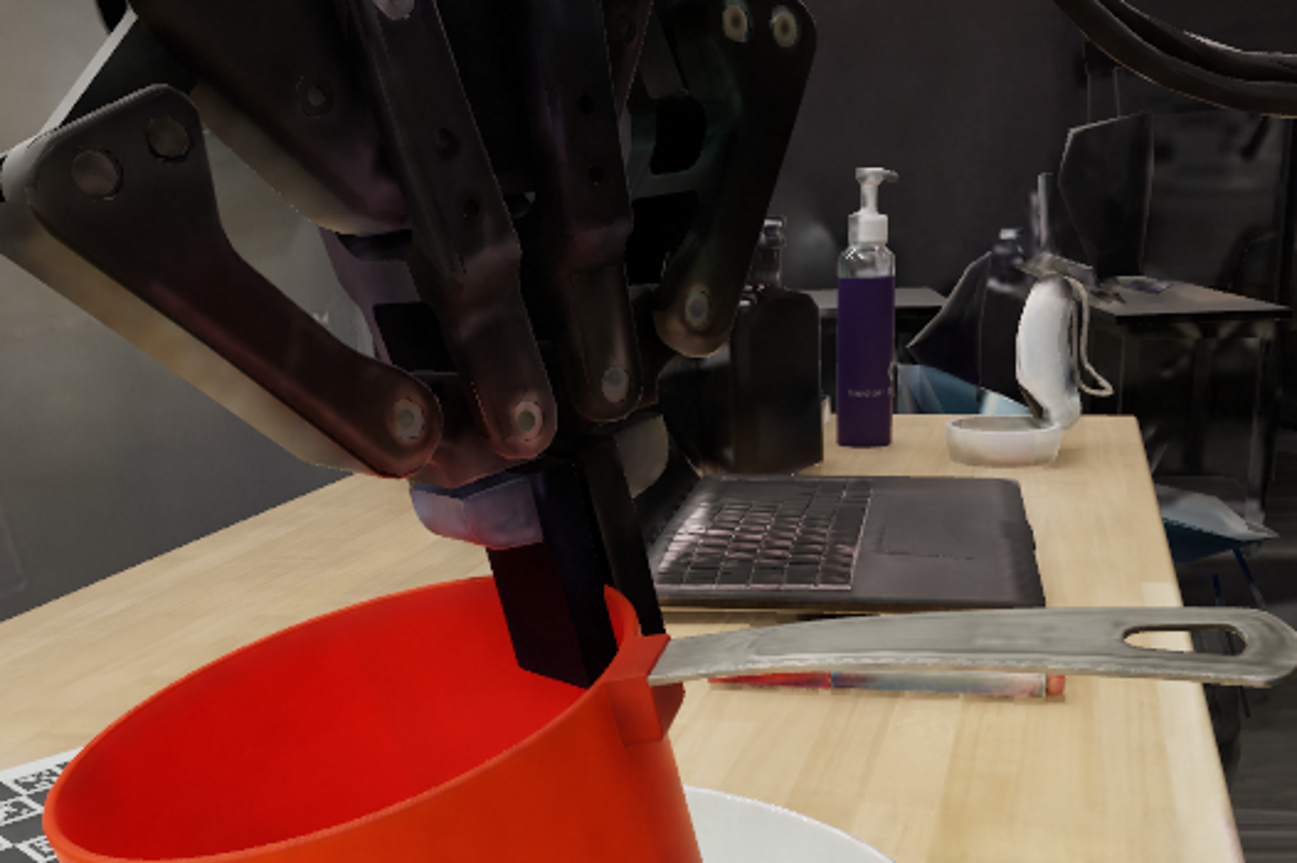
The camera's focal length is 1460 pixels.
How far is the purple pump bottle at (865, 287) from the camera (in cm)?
112.7
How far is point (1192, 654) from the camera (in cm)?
17.2
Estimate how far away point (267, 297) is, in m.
0.180
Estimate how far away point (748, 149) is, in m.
0.225
